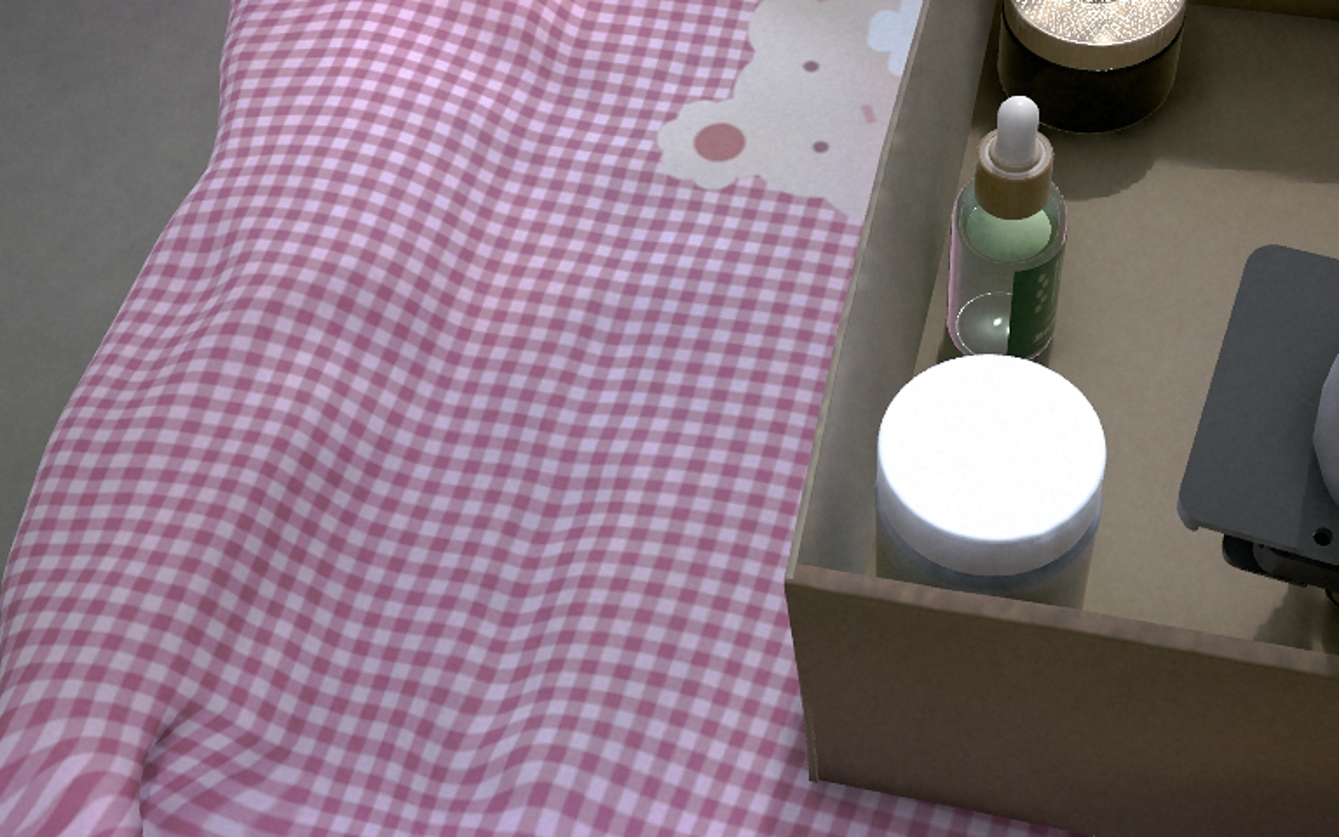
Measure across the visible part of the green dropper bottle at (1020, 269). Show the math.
True size ≈ 3.1 cm
Endpoints: (948, 266), (1061, 272)
Size in the image = √((1061 - 948)² + (272 - 266)²) = 113 px
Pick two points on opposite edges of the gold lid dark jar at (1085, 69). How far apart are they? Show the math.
True size ≈ 5.3 cm
Endpoints: (997, 64), (1174, 74)
Size in the image = √((1174 - 997)² + (74 - 64)²) = 177 px
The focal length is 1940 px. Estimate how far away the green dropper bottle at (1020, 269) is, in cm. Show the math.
Depth = focal length · true size / size in the image = 1940 · 3.1 / 113 = 53.2 cm
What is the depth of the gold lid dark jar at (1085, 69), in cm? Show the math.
Depth = focal length · true size / size in the image = 1940 · 5.3 / 177 = 58.1 cm
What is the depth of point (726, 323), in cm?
57.2
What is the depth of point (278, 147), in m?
0.600
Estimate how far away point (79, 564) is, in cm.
51.0
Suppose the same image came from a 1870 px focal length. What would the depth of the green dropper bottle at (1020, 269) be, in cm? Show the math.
Depth = focal length · true size / size in the image = 1870 · 3.1 / 113 = 51.3 cm
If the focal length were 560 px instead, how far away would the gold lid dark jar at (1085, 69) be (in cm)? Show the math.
Depth = focal length · true size / size in the image = 560 · 5.3 / 177 = 16.8 cm
